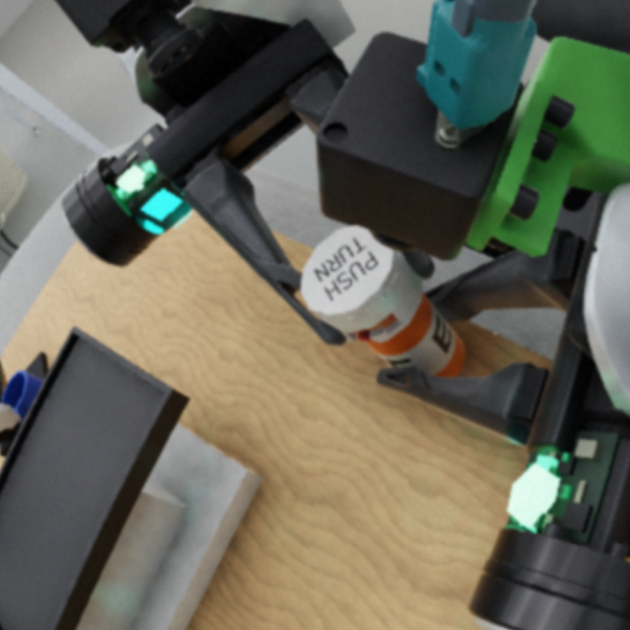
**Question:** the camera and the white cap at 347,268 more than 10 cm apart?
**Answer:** yes

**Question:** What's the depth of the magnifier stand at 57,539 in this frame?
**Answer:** 20.2 cm

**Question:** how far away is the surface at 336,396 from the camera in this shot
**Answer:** 24.6 cm

